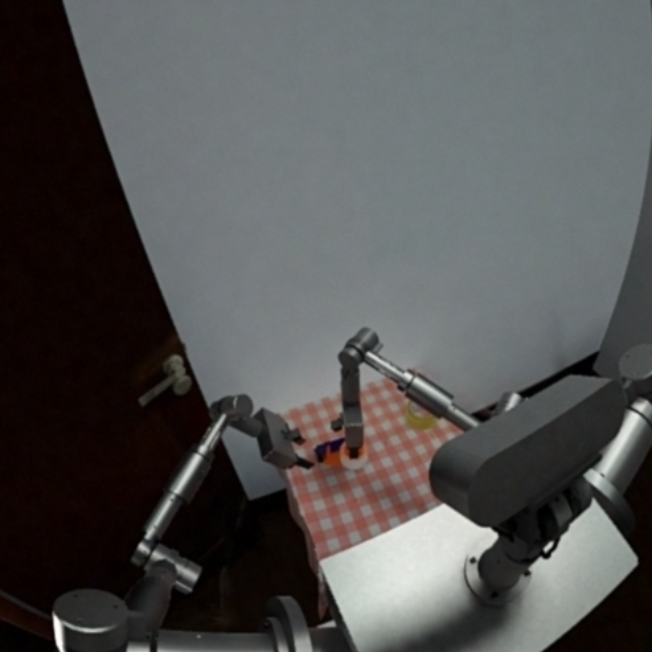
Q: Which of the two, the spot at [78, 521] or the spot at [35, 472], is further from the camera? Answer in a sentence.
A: The spot at [78, 521] is further.
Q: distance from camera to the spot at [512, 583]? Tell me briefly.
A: 26.2 cm, roughly.
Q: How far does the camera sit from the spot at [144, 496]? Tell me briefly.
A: About 91.4 cm.
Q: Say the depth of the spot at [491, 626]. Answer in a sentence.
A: The camera is 24.2 cm from the spot at [491, 626].
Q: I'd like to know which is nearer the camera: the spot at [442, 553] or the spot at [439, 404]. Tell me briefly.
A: The spot at [442, 553].
